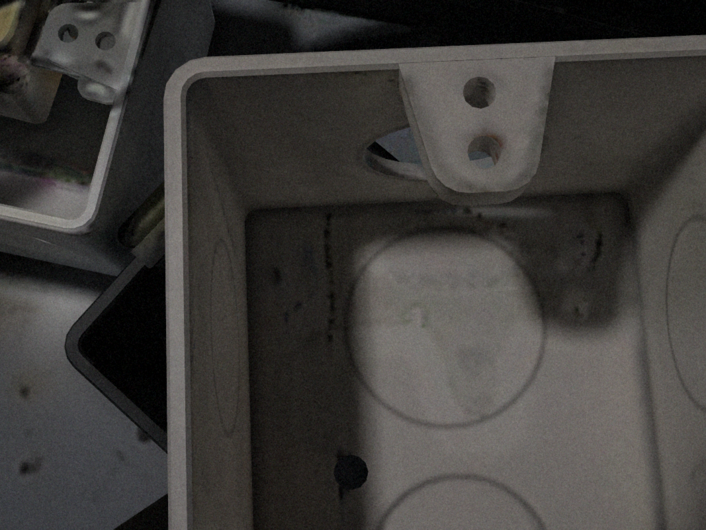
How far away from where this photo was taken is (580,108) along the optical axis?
0.106m

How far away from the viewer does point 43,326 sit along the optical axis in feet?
0.631

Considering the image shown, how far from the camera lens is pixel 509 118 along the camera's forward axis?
3.63 inches

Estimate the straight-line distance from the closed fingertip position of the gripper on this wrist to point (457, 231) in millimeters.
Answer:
43

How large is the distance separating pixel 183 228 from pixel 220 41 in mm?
120

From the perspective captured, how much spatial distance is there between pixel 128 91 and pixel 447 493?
76 mm

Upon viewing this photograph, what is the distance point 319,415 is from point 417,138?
0.050 metres

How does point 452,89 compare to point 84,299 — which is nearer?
point 452,89

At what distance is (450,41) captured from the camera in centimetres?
20.2

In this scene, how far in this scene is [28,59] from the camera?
0.496 ft

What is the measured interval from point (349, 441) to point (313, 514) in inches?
0.41

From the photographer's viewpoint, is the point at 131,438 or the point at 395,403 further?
the point at 131,438

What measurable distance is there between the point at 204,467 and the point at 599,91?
0.179 ft

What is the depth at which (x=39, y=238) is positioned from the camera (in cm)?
16.0

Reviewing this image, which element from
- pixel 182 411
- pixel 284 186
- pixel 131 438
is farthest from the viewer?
pixel 131 438

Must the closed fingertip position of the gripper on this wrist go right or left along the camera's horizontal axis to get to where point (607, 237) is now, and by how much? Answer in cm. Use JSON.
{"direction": "right", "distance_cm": 2.3}

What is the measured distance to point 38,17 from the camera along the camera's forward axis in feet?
0.501

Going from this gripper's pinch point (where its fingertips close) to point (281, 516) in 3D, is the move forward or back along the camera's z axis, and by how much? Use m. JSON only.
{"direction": "forward", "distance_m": 0.019}

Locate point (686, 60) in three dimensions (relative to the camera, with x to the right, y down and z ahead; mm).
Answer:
(32, -20, 95)

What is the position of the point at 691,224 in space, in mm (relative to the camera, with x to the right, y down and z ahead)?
(39, -5, 115)

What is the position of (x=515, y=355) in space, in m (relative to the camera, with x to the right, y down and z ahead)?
(0.022, 0.012, 0.133)

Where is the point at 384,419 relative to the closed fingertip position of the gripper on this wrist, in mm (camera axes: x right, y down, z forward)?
(-8, -8, 22)

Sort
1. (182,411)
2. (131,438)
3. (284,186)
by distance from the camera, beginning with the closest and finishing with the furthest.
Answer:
(182,411) → (284,186) → (131,438)

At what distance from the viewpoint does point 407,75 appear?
0.305 ft

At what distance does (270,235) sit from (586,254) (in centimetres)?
4.4

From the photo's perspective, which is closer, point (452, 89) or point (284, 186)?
point (452, 89)

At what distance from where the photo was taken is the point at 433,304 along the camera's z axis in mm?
134
